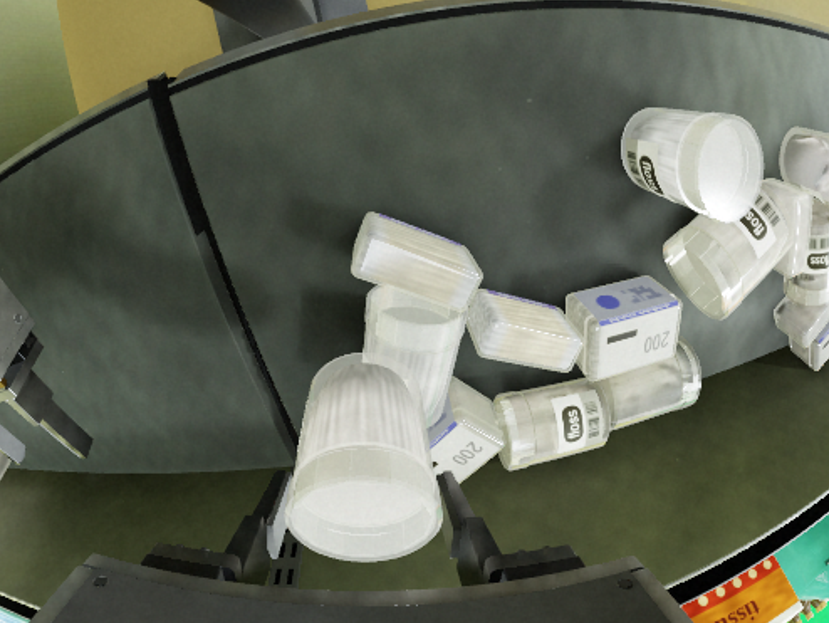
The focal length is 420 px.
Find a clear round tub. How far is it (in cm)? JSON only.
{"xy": [358, 407], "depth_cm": 17.2}
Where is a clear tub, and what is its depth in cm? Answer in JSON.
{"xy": [569, 420], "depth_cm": 27.8}
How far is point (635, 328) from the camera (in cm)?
24.1
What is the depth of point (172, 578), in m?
0.082
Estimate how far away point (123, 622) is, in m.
0.064
